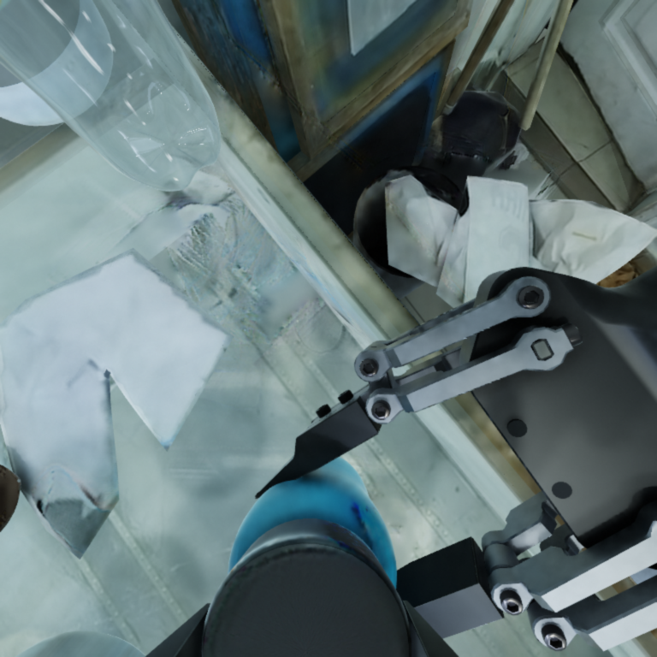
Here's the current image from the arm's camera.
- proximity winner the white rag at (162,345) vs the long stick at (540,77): The white rag.
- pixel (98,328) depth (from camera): 17.7 cm.
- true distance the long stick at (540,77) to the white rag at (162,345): 82.3 cm.
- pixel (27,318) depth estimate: 17.7 cm.
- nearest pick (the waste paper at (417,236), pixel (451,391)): Pixel (451,391).
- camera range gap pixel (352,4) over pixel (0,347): 24.2 cm.
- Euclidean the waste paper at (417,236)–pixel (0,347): 48.6 cm.
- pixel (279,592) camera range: 8.2 cm.
